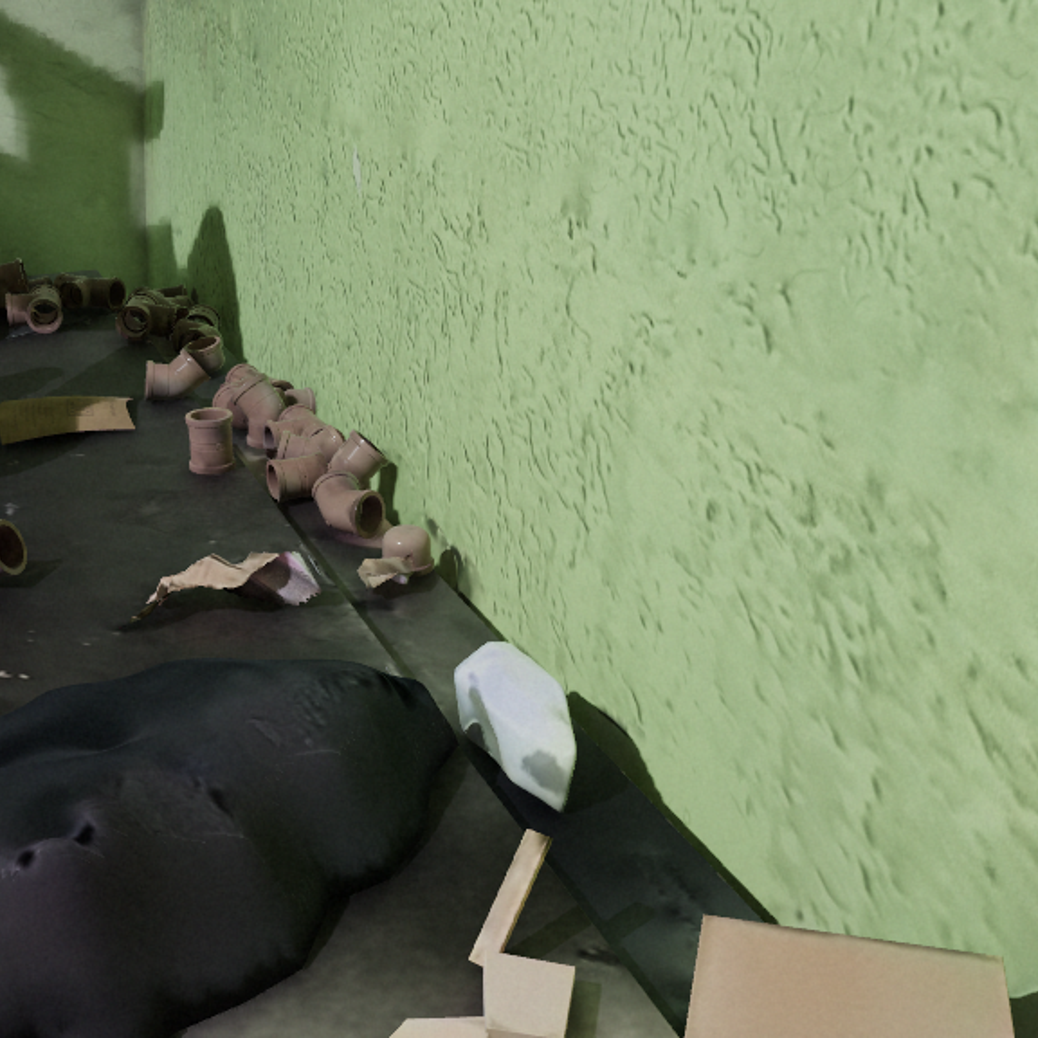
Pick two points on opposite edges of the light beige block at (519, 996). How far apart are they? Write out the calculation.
Real size ≈ 3.2 cm
Edges: (483, 993), (571, 1002)
Apparent size = √((571 - 483)² + (1002 - 993)²) = 88 px
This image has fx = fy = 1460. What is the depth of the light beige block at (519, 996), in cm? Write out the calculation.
Depth = focal length · real size / apparent size = 1460 · 3.2 / 88 = 53.1 cm
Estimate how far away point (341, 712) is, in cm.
63.8
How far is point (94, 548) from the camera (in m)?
0.960
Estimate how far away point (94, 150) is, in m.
1.754
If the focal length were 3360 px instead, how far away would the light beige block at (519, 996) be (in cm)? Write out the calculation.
Depth = focal length · real size / apparent size = 3360 · 3.2 / 88 = 122.2 cm
